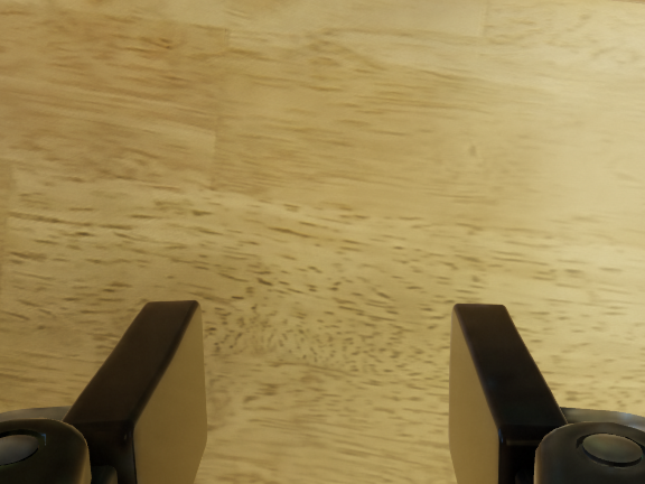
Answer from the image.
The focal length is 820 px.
If I'm looking through this camera, how far away is the point at (198, 14)?
326 millimeters
Estimate the distance between the camera and the point at (260, 63).
324 millimeters
depth from camera for the point at (141, 351)
92 millimeters
Along the viewing direction, how far away is the point at (122, 260)?
336 millimeters
